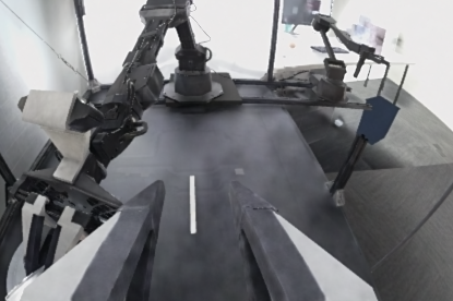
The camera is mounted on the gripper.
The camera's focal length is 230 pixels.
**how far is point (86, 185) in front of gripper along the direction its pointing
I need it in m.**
0.061

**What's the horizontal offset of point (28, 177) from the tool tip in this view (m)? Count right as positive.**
-0.193

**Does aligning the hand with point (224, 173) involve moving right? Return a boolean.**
True

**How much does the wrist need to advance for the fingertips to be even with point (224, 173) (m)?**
0.299

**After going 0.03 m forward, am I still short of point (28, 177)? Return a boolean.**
True

